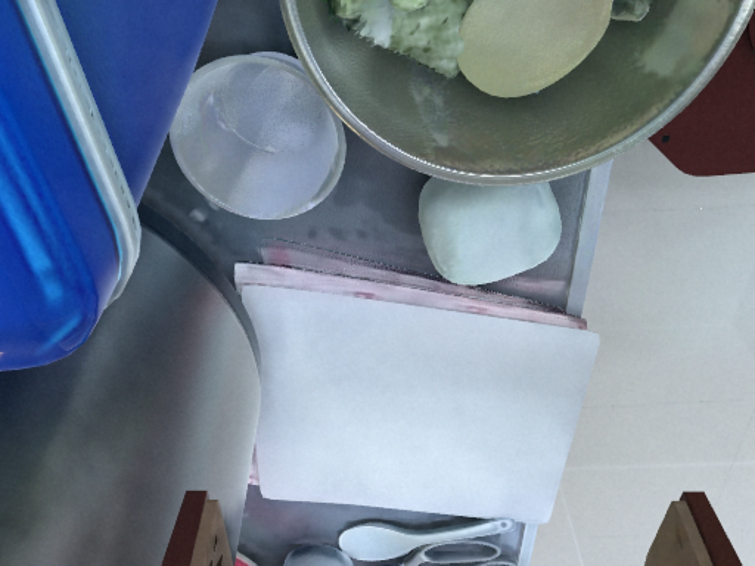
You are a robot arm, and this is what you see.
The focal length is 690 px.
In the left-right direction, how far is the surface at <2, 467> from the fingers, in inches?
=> 6.6 inches to the left
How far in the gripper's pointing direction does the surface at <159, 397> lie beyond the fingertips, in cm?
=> 19.3 centimetres
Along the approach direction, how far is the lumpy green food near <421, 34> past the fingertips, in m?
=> 0.299 metres
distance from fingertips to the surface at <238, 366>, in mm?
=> 368 millimetres
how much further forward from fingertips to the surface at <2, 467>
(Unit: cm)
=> 11.2 centimetres
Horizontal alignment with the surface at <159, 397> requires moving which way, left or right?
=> Left
